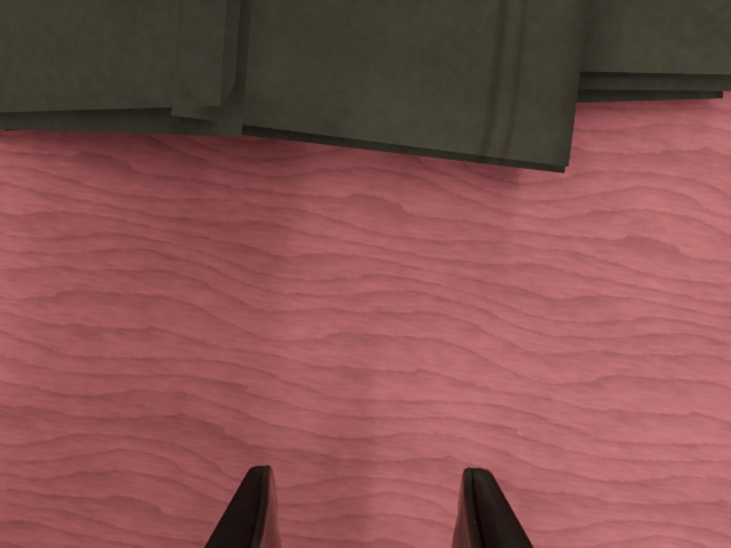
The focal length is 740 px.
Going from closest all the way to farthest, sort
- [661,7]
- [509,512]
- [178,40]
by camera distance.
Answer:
[509,512] < [178,40] < [661,7]

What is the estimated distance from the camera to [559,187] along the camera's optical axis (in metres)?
0.170

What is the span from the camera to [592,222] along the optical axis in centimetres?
17.0

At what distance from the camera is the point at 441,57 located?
13.4 centimetres

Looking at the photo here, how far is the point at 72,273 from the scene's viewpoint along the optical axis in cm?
17.4

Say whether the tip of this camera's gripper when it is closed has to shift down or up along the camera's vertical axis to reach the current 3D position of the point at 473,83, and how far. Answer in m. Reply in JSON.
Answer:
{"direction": "up", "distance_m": 0.070}

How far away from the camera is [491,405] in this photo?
0.567ft

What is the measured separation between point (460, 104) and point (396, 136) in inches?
0.53

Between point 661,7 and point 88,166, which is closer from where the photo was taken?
point 661,7

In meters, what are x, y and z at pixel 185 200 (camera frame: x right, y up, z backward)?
(-0.042, 0.017, -0.172)

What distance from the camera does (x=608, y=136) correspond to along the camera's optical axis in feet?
0.554

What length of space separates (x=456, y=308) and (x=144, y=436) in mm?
80

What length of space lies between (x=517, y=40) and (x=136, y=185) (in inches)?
3.62

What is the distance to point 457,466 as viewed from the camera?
0.570ft

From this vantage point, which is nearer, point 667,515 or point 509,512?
point 509,512

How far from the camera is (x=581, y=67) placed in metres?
0.153

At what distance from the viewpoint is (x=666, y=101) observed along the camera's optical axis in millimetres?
168

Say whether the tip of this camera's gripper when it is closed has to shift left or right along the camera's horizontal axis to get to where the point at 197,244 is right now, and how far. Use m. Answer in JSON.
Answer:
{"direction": "left", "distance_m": 0.039}

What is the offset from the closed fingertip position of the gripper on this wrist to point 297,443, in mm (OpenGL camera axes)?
(-16, -6, -62)

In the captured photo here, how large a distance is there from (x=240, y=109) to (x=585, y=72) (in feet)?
0.251

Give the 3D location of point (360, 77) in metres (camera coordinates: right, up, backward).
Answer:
(-0.001, 0.035, -0.130)

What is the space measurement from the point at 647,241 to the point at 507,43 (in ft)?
0.201

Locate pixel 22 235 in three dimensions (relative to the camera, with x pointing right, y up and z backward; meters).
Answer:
(-0.081, 0.009, -0.174)

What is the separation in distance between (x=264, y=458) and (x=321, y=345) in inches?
1.20

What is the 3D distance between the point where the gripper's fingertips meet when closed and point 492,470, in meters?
0.069

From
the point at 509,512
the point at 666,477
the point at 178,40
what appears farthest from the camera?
the point at 666,477

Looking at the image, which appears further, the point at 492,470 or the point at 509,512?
the point at 492,470
